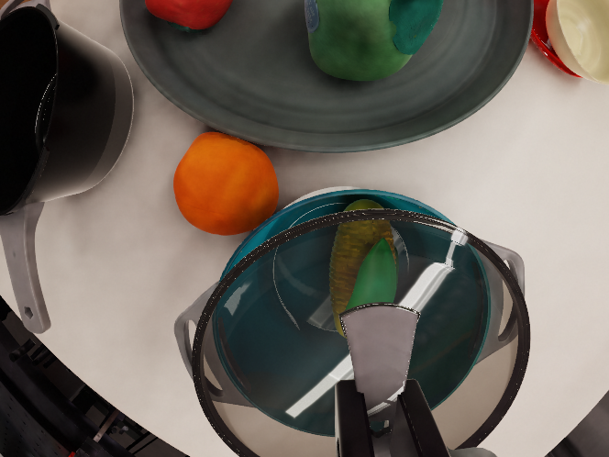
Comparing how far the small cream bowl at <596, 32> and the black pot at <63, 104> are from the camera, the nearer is the black pot.
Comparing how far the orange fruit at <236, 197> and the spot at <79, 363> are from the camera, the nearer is the orange fruit at <236, 197>.
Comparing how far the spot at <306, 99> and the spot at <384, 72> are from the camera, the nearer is the spot at <384, 72>.
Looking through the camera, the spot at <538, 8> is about 5.8 inches away.
